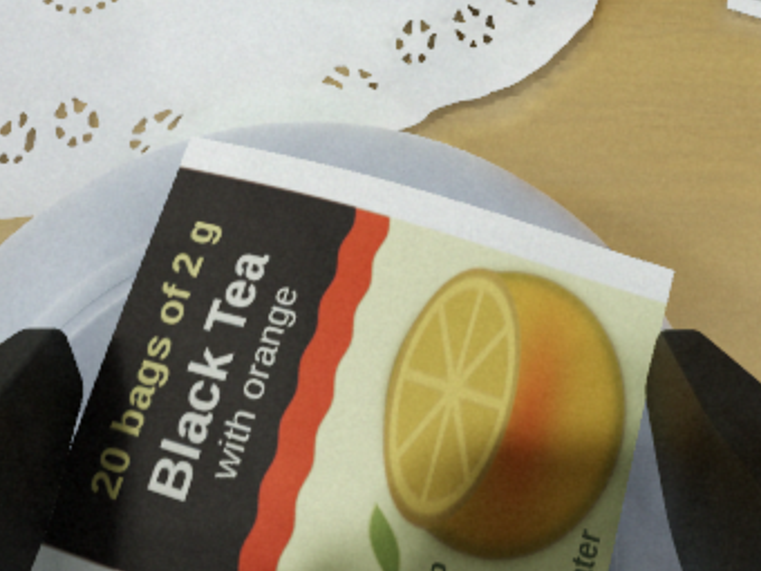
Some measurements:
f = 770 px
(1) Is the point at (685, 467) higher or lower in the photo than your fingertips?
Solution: lower
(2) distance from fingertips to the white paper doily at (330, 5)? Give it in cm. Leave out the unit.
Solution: 14.4
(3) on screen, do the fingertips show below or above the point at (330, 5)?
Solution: below
